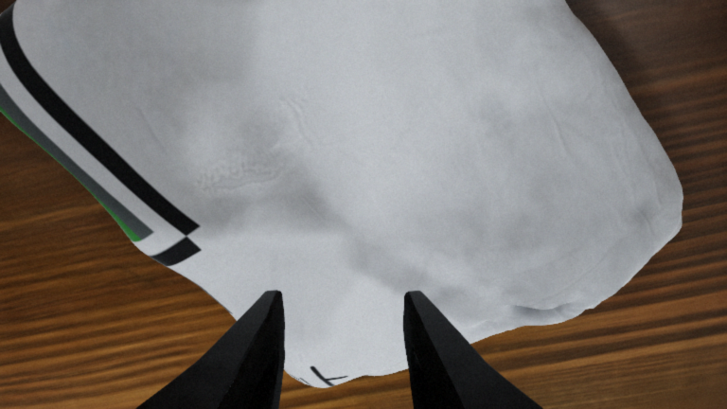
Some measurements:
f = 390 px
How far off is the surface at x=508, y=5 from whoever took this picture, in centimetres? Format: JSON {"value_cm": 9.6}
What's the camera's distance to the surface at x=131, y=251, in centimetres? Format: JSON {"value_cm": 16.5}
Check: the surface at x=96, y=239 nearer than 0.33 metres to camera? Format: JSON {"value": true}
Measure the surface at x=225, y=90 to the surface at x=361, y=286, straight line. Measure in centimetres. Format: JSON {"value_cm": 7.3}
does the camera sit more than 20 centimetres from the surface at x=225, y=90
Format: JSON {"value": false}
